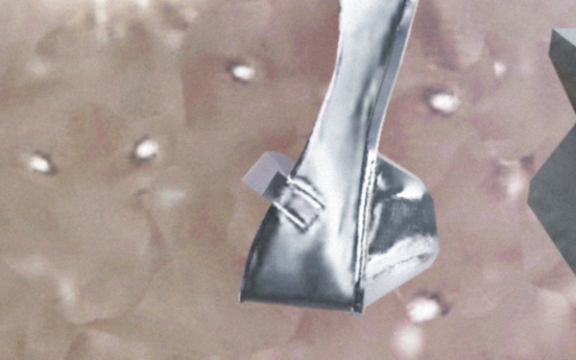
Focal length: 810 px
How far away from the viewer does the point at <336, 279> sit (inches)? Approximately 13.2 in
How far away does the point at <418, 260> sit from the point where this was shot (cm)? Approximately 33.9 cm
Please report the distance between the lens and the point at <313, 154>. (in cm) Approximately 32.5 cm
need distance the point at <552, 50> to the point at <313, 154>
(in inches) Approximately 9.3 in
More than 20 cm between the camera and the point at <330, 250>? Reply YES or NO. YES
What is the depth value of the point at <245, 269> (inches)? Approximately 13.5 in
